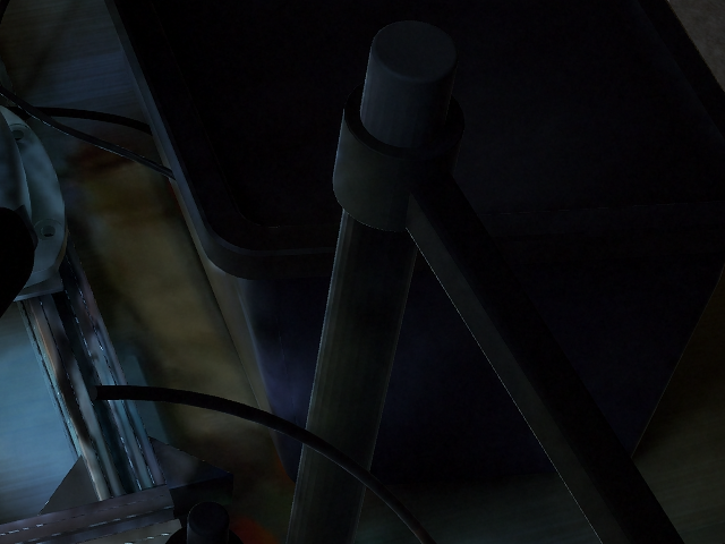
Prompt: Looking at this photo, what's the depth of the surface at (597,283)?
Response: 1082 millimeters

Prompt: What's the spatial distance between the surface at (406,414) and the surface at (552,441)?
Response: 317 millimeters

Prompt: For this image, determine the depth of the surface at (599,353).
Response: 1125 millimeters

